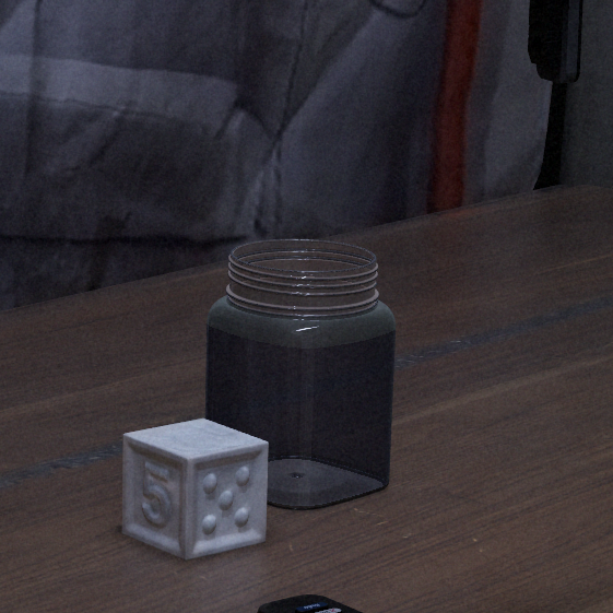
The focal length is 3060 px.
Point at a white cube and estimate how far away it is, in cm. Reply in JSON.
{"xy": [219, 468], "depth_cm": 154.0}
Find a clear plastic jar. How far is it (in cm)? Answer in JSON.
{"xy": [331, 349], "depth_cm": 160.6}
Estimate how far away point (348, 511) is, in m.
1.63
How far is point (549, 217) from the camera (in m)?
2.38
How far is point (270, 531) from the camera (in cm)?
159.2
